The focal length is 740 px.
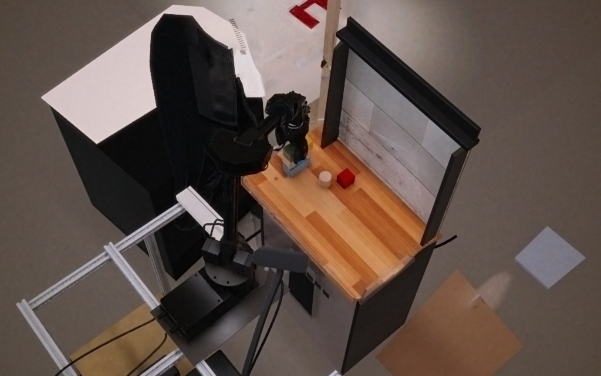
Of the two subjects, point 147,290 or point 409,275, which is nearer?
point 147,290

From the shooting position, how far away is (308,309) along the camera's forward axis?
6.138 ft

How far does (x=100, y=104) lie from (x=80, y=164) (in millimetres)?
247

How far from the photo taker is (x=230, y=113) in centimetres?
179.4

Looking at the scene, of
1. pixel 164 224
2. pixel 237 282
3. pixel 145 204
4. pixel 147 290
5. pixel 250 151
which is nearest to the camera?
pixel 250 151

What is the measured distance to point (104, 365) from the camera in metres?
1.83

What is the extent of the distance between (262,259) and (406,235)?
0.53 metres

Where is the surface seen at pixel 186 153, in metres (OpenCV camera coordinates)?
(-0.270, -0.082, 1.750)

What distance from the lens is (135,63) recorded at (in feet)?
6.31

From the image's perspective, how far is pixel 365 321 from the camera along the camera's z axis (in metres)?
1.73

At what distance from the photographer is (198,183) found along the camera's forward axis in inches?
70.49

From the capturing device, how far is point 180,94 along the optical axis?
184.0cm

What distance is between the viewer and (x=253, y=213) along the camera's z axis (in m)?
2.25

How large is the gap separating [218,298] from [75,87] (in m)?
0.75

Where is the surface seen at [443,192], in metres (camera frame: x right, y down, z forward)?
(0.276, 0.009, 1.423)

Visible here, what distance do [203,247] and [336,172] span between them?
420 millimetres

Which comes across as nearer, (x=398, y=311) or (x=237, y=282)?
(x=237, y=282)
